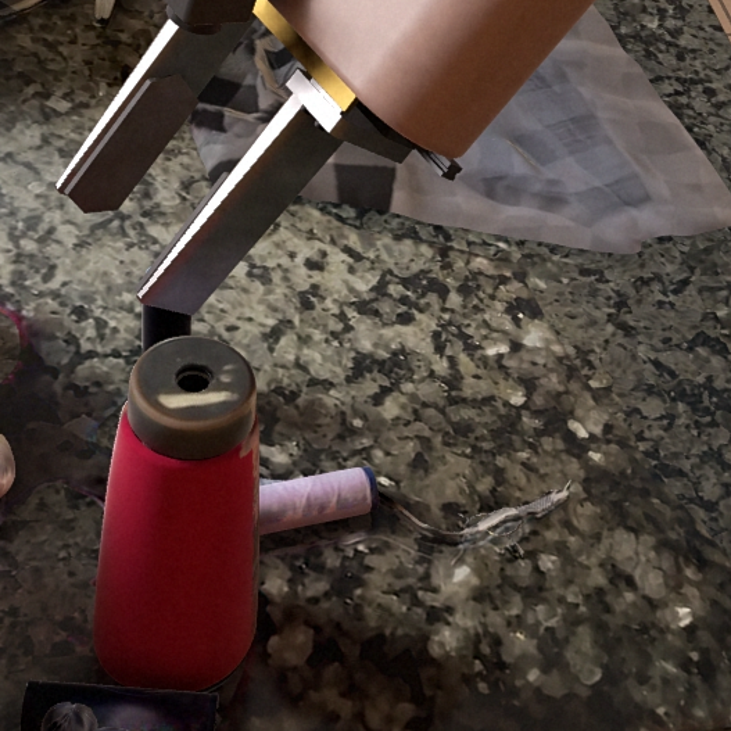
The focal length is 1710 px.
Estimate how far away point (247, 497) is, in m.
0.486
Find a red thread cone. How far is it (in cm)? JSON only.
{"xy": [190, 611], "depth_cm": 50.4}
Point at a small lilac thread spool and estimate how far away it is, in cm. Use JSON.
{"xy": [303, 505], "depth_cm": 58.4}
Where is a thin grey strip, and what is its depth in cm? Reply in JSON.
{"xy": [545, 500], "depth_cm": 62.0}
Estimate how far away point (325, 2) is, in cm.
50.6
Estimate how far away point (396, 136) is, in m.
0.524
